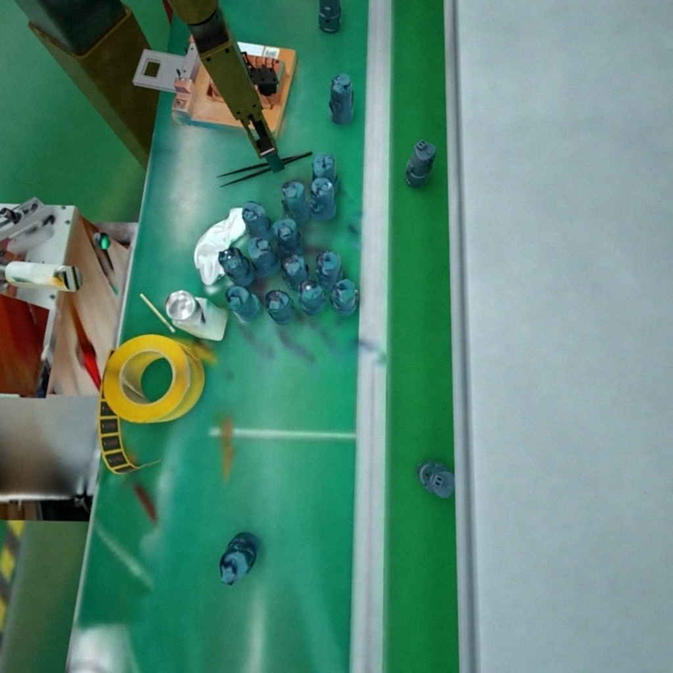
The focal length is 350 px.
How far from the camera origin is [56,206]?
0.51 m

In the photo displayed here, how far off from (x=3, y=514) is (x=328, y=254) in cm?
66.2

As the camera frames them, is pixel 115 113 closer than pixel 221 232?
No

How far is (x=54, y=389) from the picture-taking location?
1.597ft

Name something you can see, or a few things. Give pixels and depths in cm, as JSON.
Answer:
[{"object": "yellow tape roll", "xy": [117, 381], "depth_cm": 51.8}, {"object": "blue cylinder", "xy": [257, 216], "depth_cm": 55.0}]

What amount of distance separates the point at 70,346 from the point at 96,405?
0.426 feet

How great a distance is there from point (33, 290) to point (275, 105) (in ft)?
1.66

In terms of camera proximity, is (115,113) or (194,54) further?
(115,113)

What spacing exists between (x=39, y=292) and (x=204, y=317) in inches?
8.96

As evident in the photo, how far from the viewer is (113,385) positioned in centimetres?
51.7

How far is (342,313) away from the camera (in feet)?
1.89

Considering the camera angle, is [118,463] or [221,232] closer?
[118,463]

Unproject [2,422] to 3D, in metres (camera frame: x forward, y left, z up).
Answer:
(0.588, 0.559, -0.144)

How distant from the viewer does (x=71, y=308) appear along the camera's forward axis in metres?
0.52

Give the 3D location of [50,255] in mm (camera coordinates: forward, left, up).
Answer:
(498, 405, 114)

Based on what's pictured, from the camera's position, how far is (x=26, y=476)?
1.874 ft

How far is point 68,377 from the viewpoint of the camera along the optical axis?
1.682 ft

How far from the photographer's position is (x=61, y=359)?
49.8cm
